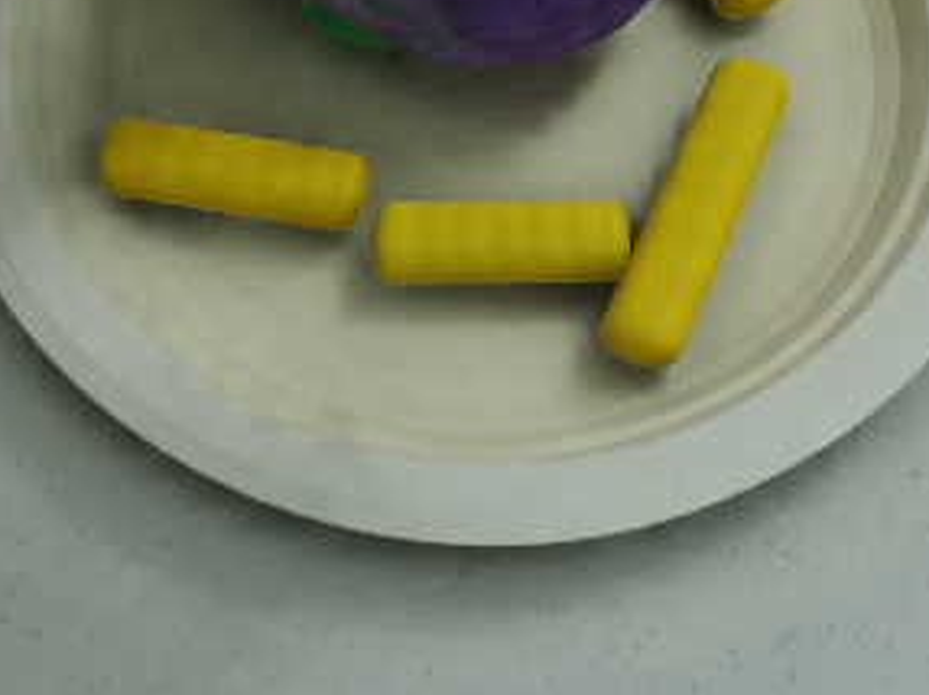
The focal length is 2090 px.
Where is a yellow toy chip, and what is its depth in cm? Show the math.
Position in the image: (170, 160)
Endpoints: (97, 152), (366, 194)
Size in the image = sqrt((366 - 97)^2 + (194 - 152)^2) = 272 px
Actual size: about 4.3 cm
Distance from the camera = focal length * actual size / size in the image = 2090 * 4.3 / 272 = 33.0 cm
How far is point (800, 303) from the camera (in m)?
0.314
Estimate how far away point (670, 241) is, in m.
0.312
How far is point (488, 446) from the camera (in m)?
0.302
